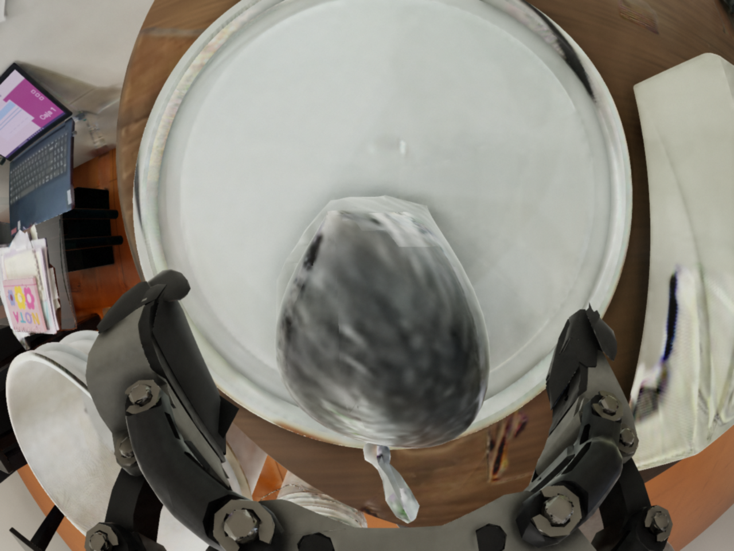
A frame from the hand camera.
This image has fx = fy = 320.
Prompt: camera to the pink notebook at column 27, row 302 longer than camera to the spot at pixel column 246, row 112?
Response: yes

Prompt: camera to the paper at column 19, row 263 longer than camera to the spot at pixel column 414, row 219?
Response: yes

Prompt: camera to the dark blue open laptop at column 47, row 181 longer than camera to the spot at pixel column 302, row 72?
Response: yes

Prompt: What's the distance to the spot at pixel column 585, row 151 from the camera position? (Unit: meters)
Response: approx. 0.158m

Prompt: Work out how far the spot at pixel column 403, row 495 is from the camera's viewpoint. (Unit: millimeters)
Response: approx. 101mm

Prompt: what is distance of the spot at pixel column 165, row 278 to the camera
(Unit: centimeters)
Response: approx. 7.4cm

